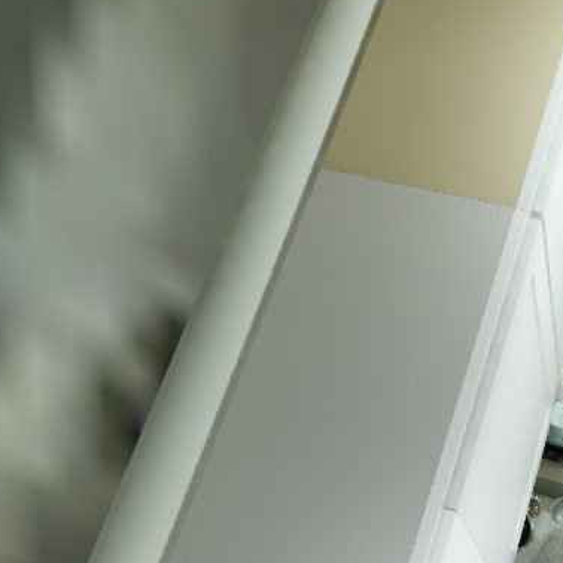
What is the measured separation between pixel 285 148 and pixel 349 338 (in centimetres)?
27.5

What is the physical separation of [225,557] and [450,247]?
0.501 metres

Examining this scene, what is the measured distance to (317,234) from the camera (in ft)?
5.061

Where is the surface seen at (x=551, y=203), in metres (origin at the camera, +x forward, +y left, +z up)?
(1.523, -0.387, 0.111)

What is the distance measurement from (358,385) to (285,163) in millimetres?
322

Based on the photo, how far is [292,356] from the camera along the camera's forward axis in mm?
1479

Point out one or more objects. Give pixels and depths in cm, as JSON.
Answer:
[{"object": "clear blender jar", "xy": [553, 548], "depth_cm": 266.1}]

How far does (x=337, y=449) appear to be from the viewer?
4.629 feet

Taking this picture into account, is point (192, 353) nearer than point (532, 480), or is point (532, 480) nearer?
point (192, 353)

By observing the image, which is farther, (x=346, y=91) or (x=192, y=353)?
(x=346, y=91)

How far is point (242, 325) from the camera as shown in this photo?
4.897 ft

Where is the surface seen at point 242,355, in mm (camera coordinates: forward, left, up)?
(1516, 53, -101)

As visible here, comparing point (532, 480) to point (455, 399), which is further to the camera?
point (532, 480)

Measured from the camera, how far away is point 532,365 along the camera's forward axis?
1.748 m

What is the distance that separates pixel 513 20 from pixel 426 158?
10.46 inches

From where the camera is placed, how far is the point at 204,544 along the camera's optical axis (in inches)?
55.49

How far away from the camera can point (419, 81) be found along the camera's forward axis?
1.600 meters

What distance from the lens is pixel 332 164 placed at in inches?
62.26
